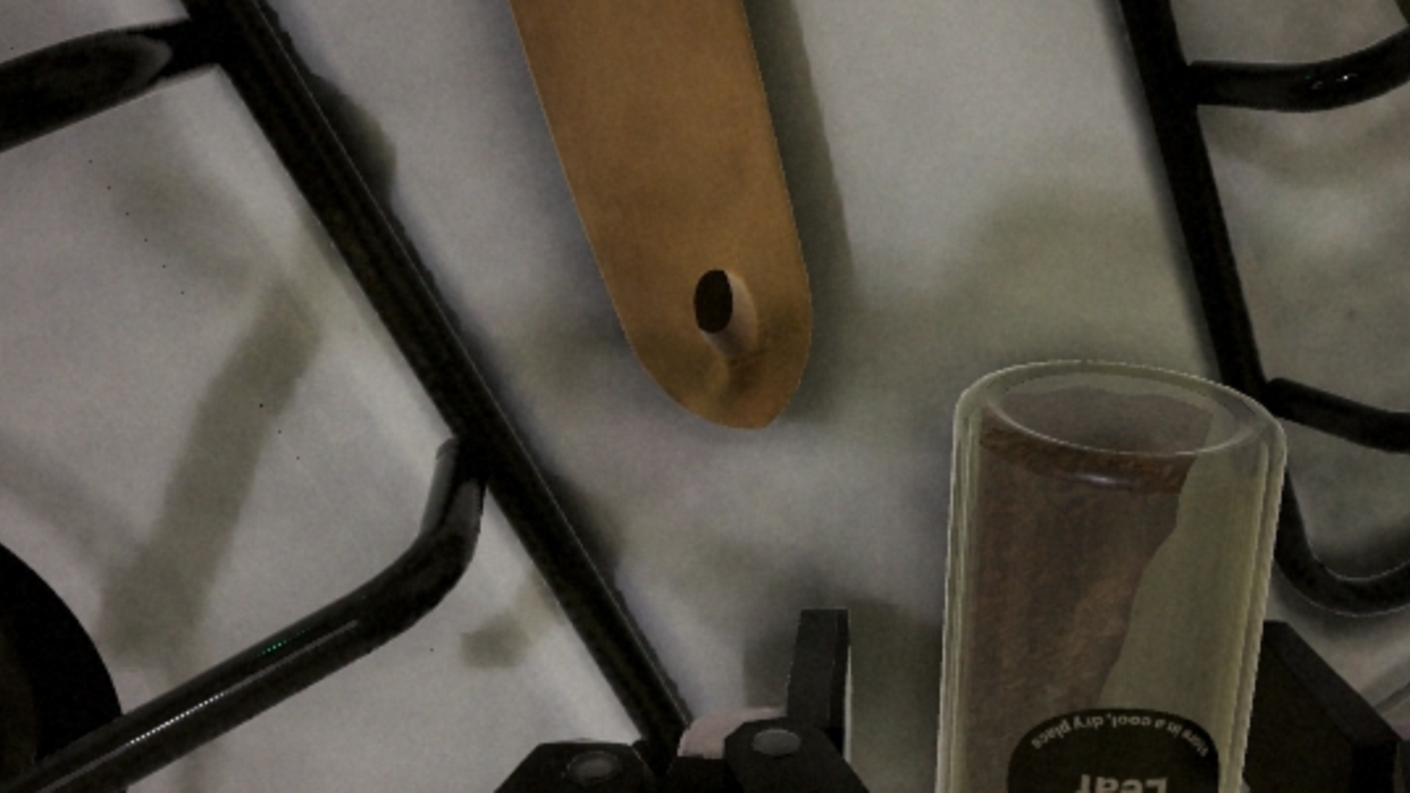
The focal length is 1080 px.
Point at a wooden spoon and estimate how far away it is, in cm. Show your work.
Location: (699, 119)
Opposite edges: (557, 154), (763, 93)
Apparent size = sqrt((763 - 557)**2 + (154 - 93)**2) = 215 px
True size ~ 2.4 cm
Distance = focal length * true size / apparent size = 1080 * 2.4 / 215 = 12.1 cm
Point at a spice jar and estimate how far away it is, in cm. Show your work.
Location: (1140, 581)
Opposite edges: (948, 573), (1268, 589)
Apparent size = sqrt((1268 - 948)**2 + (589 - 573)**2) = 320 px
True size ~ 4.0 cm
Distance = focal length * true size / apparent size = 1080 * 4.0 / 320 = 13.5 cm
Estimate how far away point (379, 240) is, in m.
0.126
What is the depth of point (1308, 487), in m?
0.217
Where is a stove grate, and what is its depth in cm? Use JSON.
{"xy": [287, 108], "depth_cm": 11.9}
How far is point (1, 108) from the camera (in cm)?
8.8
